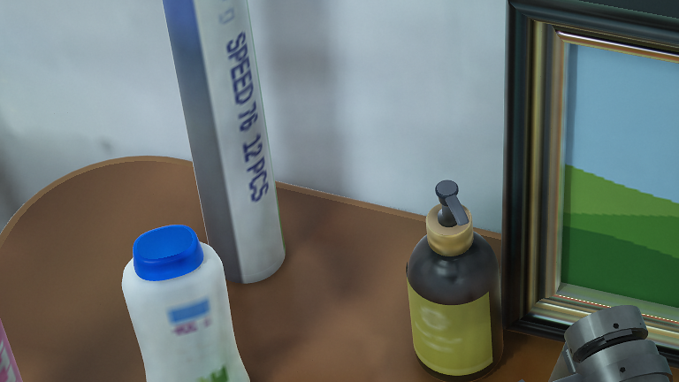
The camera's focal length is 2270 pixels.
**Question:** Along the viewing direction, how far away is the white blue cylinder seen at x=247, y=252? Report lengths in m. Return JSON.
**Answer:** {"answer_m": 1.95}

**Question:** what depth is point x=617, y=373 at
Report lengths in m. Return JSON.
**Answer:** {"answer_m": 1.41}

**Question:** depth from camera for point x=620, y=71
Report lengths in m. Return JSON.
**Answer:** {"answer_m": 1.73}

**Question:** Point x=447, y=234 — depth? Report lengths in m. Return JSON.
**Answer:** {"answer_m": 1.78}

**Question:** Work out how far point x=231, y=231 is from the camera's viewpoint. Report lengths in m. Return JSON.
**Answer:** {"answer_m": 1.93}

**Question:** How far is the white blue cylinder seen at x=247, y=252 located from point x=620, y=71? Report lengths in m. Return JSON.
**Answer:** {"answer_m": 0.39}

